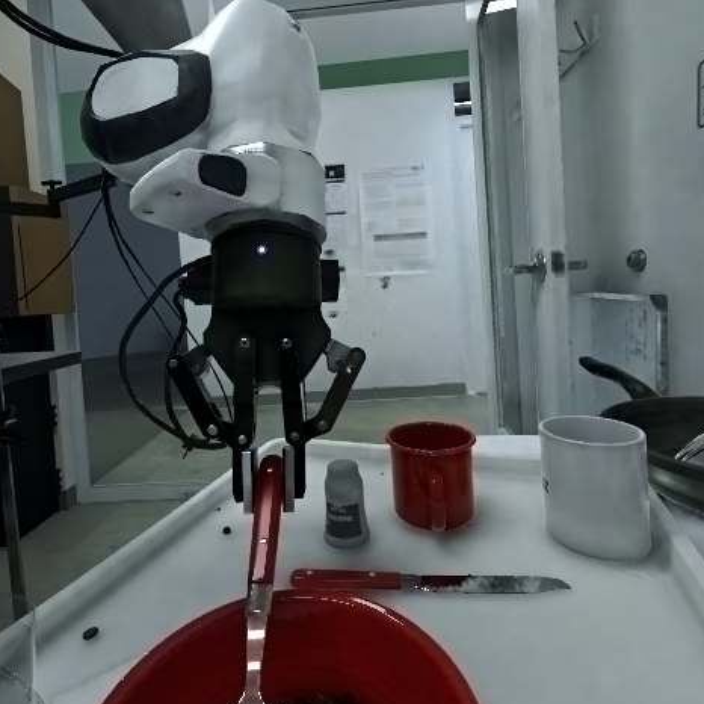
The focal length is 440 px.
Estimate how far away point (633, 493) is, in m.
0.35
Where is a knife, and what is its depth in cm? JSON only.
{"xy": [327, 580], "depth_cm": 34.2}
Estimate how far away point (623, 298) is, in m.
1.21
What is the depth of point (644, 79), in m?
1.09
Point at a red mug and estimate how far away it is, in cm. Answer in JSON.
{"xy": [431, 478], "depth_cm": 39.4}
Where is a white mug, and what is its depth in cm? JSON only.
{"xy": [592, 472], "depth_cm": 35.6}
